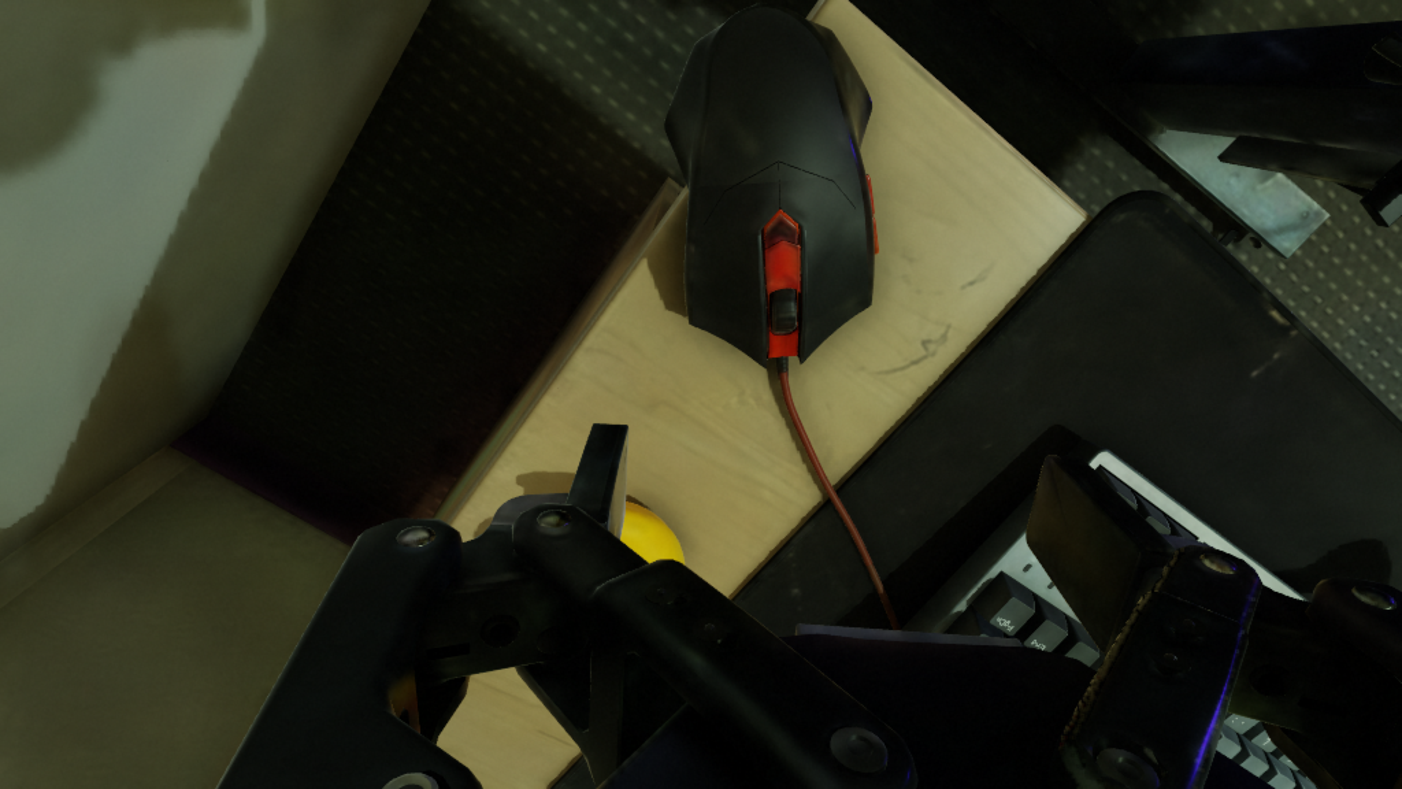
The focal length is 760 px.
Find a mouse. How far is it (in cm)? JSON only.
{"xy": [752, 285], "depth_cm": 26.0}
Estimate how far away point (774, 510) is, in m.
0.328
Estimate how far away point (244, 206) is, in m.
0.815
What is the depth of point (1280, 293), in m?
1.082
